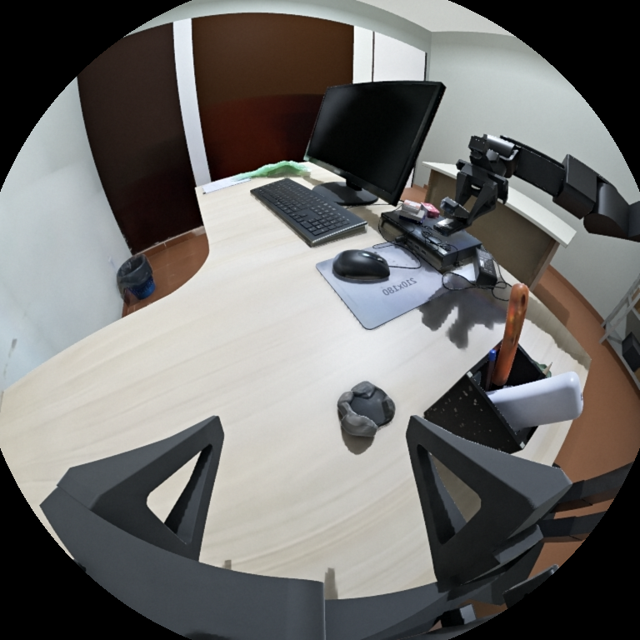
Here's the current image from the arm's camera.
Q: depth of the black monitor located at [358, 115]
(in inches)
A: 19.5 in
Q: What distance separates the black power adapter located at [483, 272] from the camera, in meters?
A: 0.392 m
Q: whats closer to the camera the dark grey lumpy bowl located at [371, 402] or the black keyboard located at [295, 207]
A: the dark grey lumpy bowl
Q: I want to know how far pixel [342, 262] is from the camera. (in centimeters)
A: 39.5 cm
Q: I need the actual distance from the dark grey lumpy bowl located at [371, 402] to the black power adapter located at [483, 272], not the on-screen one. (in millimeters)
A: 355 mm
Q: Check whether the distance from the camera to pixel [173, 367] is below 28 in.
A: yes
